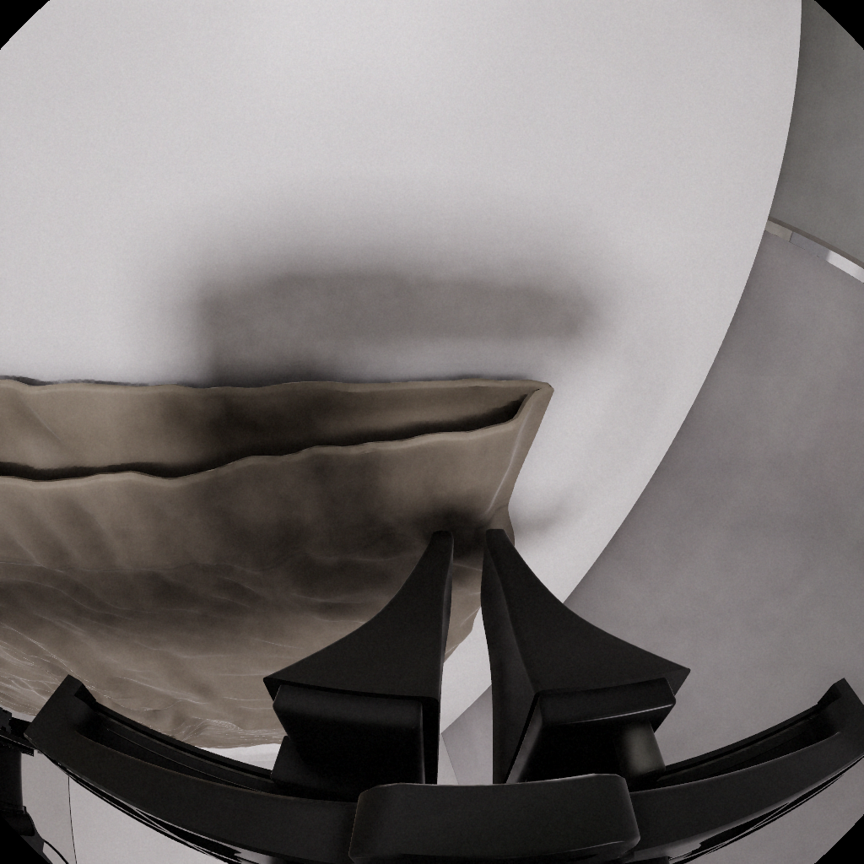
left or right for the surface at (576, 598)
Right
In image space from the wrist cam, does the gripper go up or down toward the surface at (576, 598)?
Down
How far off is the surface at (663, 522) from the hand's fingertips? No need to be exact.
~11 centimeters
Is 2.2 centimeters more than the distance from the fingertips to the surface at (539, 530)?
No
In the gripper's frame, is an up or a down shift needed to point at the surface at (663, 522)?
Down
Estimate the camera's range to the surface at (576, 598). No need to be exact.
~23 centimeters
